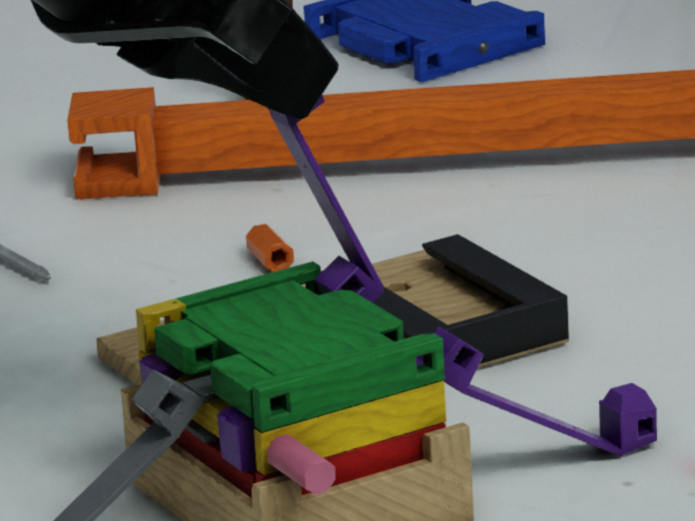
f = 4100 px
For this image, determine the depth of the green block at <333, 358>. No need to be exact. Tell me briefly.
Close to 1.3 meters.
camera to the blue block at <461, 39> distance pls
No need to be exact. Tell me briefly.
Depth: 1.7 meters.
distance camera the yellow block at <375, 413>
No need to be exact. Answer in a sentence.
The yellow block at <375, 413> sits about 1.3 meters away.
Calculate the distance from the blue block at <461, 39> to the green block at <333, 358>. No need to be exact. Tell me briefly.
approx 0.5 meters
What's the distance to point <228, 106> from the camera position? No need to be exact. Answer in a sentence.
The camera is 1.6 meters from point <228, 106>.
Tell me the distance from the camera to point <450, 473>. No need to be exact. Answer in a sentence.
It's 1.3 meters away.
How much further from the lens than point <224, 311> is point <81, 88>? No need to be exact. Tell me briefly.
Around 0.4 meters, I think.
